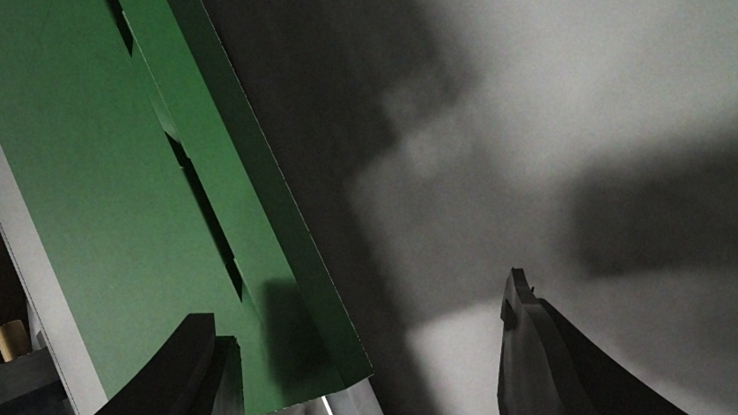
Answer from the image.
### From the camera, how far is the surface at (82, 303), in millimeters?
roughly 204 millimetres

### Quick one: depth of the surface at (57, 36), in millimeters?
roughly 163 millimetres

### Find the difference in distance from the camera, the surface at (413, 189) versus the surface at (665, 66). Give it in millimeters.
roughly 48 millimetres

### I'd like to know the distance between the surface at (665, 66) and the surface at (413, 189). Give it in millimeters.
roughly 60 millimetres

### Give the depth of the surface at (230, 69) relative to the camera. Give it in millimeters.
roughly 124 millimetres

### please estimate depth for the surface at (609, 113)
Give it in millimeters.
roughly 120 millimetres

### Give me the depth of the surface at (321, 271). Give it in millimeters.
roughly 120 millimetres

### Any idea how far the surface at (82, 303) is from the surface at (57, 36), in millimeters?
roughly 75 millimetres

